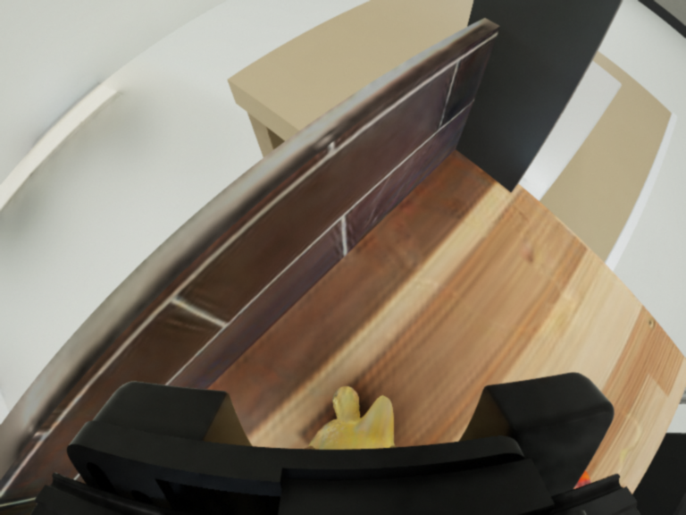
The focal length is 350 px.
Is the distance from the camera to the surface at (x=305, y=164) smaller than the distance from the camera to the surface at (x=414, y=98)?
yes
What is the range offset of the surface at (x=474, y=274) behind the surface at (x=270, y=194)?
9.3 centimeters
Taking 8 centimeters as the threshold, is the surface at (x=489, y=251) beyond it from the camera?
yes
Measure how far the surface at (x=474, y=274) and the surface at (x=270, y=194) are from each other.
13.4 centimeters
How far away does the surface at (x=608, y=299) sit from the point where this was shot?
17.6 centimeters
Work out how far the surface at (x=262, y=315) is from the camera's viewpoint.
15.4 centimeters
